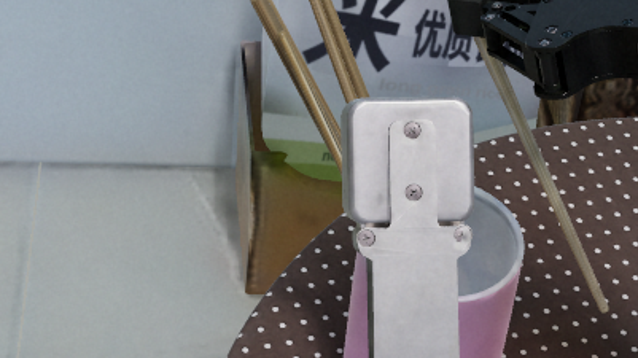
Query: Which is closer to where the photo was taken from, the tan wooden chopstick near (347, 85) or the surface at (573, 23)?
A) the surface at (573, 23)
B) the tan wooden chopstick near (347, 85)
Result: A)
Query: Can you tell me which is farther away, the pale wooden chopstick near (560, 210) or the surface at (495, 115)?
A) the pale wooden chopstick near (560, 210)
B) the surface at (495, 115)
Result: B)
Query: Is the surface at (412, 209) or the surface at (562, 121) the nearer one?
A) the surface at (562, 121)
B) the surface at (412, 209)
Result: B)
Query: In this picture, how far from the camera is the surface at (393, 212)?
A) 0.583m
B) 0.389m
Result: A)
